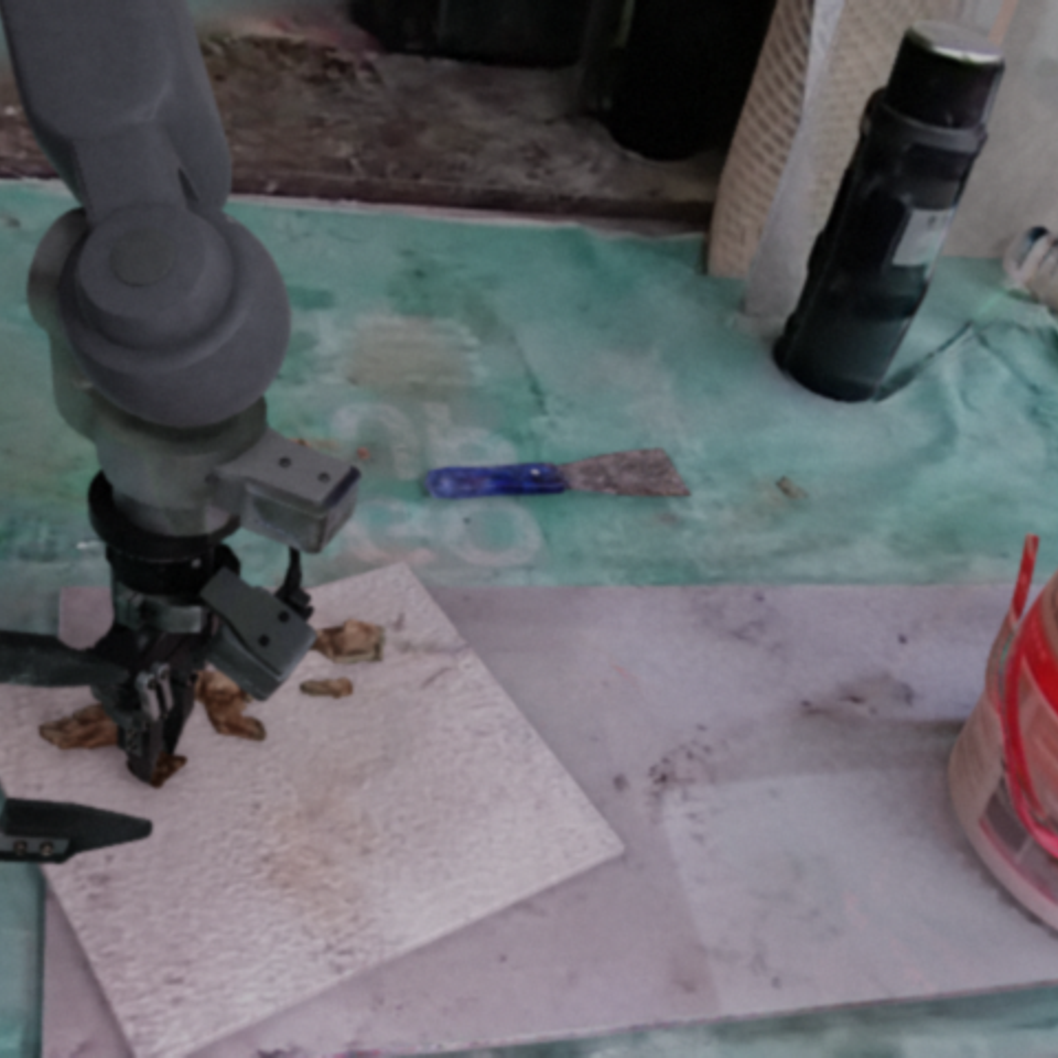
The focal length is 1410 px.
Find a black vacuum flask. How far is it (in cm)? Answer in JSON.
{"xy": [911, 148], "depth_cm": 115.8}
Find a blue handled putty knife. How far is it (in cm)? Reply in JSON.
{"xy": [519, 481], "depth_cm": 109.5}
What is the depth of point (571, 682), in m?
0.952
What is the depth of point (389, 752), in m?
0.862
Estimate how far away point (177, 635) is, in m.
0.727
